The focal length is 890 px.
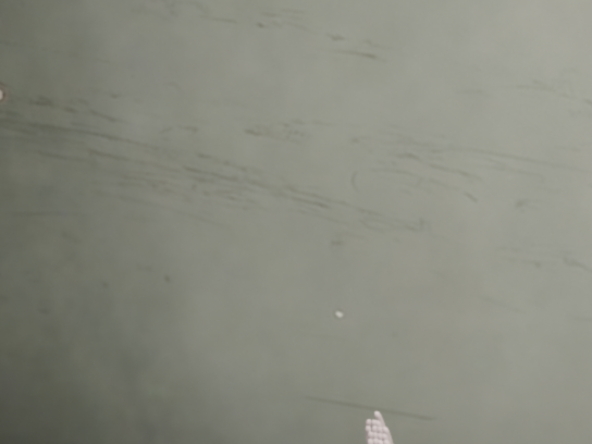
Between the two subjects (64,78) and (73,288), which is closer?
(64,78)

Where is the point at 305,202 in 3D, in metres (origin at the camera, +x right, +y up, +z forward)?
(0.008, 0.016, 0.760)

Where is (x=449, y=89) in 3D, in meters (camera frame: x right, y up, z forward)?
(0.126, 0.108, 0.720)

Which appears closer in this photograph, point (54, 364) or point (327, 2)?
point (327, 2)

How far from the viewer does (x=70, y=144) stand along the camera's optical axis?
2.469 ft

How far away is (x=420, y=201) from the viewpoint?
755 millimetres

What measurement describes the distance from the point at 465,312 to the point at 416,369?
71mm

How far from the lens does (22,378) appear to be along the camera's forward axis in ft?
2.729

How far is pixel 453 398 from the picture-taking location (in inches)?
32.22

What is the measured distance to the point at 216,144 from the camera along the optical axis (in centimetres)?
74.6

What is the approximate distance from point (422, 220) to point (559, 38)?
0.188m

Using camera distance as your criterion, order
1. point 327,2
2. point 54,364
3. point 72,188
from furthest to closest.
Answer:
point 54,364 → point 72,188 → point 327,2

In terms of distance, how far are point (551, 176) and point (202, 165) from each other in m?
0.295

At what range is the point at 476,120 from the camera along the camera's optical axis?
728mm

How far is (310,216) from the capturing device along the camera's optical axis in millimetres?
764

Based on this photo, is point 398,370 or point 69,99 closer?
point 69,99

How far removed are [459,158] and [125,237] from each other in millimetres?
296

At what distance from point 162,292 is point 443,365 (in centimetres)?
26.3

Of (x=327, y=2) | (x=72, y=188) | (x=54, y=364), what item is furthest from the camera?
(x=54, y=364)

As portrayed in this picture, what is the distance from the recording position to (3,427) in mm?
851

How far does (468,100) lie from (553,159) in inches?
3.51

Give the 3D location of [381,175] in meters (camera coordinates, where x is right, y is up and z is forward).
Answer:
(0.072, 0.039, 0.748)

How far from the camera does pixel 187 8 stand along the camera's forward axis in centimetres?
70.9
